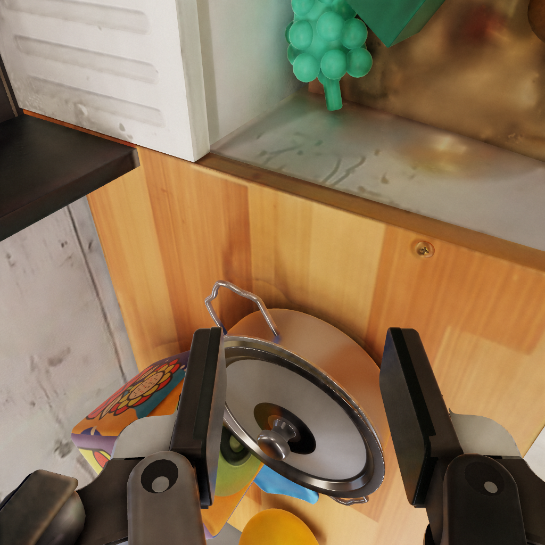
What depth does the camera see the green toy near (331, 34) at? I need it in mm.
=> 215 millimeters
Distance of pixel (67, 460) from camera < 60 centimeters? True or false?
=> True
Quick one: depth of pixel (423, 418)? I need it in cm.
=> 9.6 centimeters
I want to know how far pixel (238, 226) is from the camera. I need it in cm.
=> 21.3 centimeters
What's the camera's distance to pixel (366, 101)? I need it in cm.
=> 25.4 centimeters
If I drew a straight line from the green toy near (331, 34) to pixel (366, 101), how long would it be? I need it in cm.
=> 4.9 centimeters
